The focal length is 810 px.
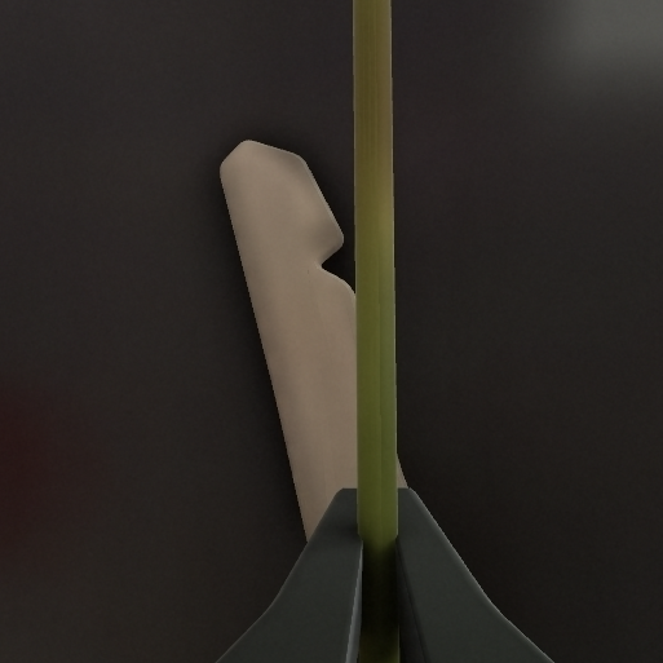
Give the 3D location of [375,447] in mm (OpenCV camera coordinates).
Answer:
(5, 13, 91)

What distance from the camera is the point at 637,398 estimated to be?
0.202 meters

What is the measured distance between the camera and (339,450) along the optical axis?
0.664ft

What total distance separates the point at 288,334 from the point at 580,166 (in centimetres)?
8.9

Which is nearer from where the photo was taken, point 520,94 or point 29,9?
point 520,94

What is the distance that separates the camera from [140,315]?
8.78 inches

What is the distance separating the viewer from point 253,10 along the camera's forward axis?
0.232 m

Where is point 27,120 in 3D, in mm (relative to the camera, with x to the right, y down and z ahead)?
(-91, -63, 237)

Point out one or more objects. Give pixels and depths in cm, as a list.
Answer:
- pink flower (372, 273): 9.2 cm

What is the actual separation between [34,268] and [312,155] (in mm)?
86

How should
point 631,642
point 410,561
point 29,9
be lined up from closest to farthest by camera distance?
point 410,561, point 631,642, point 29,9

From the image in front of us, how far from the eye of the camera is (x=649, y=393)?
20.2cm

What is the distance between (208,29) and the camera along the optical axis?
0.233m

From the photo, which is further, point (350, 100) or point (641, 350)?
point (350, 100)

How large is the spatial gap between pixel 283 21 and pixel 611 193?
104mm

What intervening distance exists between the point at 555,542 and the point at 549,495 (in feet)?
0.035

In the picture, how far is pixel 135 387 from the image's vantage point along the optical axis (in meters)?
0.220

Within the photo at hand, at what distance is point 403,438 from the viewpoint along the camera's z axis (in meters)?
0.209
